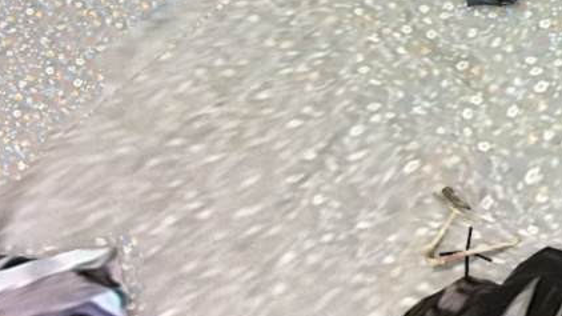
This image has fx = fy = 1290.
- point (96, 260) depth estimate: 1.6m
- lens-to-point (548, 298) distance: 1.5m
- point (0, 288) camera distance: 1.6m
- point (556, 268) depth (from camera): 1.5m
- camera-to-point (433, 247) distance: 1.5m
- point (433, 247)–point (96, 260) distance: 0.4m
